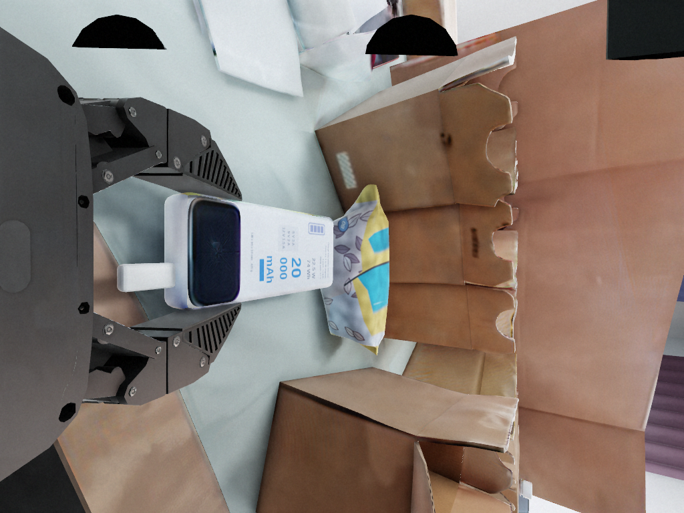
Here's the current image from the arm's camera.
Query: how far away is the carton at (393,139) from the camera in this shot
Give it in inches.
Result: 11.7 inches.
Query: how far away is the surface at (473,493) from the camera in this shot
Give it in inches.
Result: 13.5 inches.
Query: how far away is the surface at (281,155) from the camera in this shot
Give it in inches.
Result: 11.1 inches.
